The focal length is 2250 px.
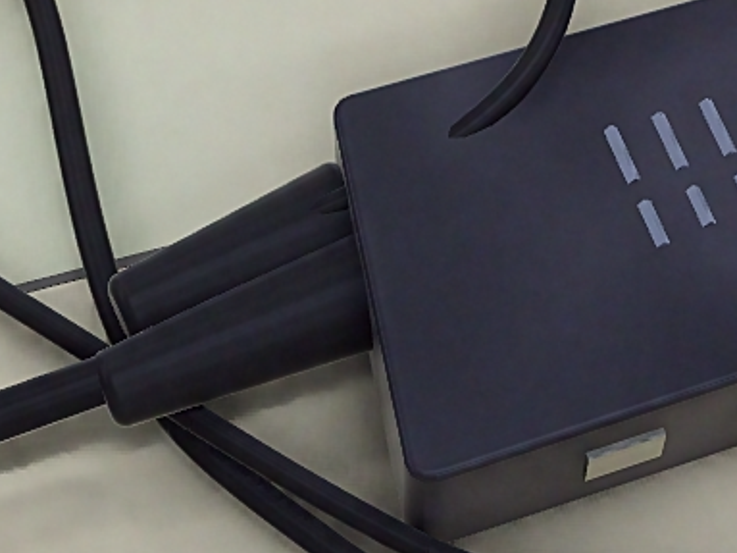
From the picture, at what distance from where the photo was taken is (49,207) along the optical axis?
0.313 meters

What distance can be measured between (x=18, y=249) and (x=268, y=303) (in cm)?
4.4

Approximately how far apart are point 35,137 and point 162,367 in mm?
52

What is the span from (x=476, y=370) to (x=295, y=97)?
0.064 meters

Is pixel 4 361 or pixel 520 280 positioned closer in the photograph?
pixel 520 280

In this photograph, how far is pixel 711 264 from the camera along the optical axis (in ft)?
0.917

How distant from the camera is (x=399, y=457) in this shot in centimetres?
27.6

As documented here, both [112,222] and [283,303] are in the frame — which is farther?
[112,222]

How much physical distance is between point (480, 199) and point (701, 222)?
0.028 meters

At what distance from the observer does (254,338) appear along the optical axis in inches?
11.15

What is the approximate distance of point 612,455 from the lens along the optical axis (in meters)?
0.277

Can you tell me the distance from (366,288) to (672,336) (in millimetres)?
39

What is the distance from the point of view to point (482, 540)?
289 mm

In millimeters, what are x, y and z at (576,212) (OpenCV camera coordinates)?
(26, -8, 283)

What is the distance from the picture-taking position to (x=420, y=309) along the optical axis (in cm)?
27.7

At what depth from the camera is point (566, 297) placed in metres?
0.278

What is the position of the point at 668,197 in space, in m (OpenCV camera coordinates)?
(0.038, -0.010, 0.284)

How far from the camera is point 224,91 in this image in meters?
0.321

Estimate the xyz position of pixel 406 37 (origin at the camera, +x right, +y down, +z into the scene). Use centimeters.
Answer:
(0.6, -3.4, 32.5)

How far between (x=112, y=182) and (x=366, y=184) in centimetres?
4.6

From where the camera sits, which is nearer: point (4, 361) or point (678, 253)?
point (678, 253)
